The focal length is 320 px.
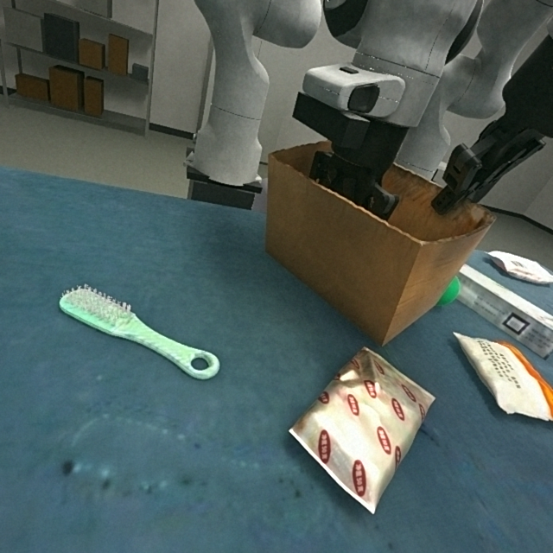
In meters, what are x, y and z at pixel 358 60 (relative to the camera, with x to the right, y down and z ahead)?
(0.079, -0.208, 0.307)

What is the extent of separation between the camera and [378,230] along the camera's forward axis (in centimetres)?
30.7

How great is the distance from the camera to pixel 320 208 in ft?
1.185

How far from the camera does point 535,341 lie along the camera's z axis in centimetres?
49.5

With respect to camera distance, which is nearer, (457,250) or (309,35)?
(457,250)

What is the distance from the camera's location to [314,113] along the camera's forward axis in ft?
1.044

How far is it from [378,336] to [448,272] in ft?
0.351

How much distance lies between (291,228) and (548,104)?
0.270m

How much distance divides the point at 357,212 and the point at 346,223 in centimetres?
2.2

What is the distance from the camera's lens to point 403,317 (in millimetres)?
367

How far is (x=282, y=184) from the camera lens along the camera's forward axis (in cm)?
39.9

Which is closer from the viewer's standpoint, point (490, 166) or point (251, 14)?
point (490, 166)

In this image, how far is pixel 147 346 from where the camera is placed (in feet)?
0.958

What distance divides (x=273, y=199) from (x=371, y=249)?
0.538 ft

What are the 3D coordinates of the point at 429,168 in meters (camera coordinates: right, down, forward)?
(0.393, -0.279, 0.819)

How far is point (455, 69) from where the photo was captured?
0.704 meters
